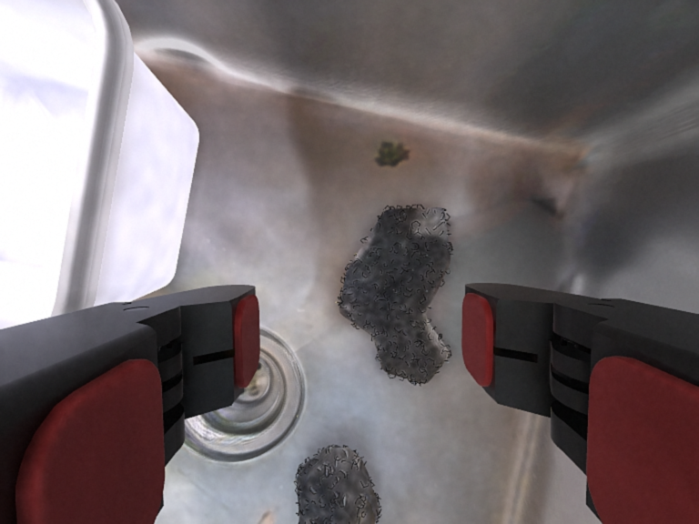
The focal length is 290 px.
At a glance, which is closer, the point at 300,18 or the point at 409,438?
the point at 300,18

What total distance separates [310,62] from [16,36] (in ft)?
0.549

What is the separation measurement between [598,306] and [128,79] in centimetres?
19.5

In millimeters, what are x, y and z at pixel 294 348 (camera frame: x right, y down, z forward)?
(-48, 75, 249)

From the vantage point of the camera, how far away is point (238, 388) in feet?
0.356

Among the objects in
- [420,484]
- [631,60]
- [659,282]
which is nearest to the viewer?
[631,60]

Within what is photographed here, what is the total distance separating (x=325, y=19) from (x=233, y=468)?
0.337 metres

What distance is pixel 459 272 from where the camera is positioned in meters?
0.241

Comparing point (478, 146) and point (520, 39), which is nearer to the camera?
point (520, 39)

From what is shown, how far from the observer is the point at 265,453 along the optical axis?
0.820 feet

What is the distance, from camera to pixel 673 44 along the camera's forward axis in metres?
0.133

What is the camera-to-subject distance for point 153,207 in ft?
0.587

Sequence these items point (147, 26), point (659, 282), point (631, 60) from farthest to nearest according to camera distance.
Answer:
point (147, 26), point (659, 282), point (631, 60)

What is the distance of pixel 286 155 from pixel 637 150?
25.4 cm

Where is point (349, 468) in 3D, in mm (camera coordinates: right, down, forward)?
(0, 157, 218)

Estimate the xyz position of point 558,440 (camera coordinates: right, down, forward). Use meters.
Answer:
(0.060, 0.051, 0.082)

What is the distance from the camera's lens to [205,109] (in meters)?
0.231

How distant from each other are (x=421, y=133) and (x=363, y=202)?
0.073 meters

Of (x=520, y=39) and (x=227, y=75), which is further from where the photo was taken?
(x=227, y=75)

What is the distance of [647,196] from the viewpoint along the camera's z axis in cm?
18.6

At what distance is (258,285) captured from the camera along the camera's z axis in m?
0.245

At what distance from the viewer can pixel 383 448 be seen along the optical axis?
24.3 cm
